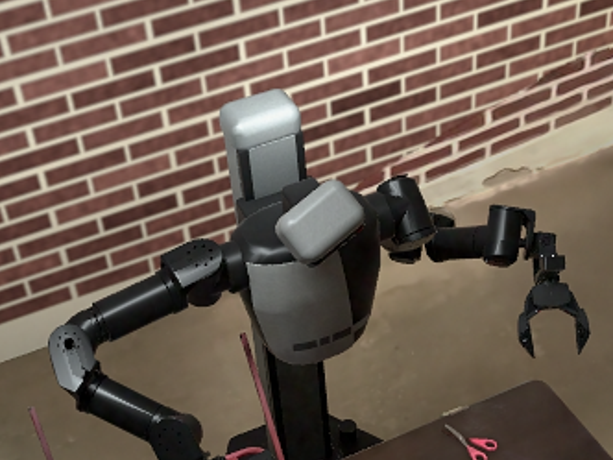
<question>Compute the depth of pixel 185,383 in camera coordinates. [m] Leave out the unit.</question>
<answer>3.88</answer>
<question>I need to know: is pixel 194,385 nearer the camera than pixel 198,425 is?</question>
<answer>nope</answer>
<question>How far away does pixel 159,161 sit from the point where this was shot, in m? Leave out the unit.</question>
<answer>3.81</answer>
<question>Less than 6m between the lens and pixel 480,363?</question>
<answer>yep</answer>
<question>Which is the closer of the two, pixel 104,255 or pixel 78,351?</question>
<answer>pixel 78,351</answer>
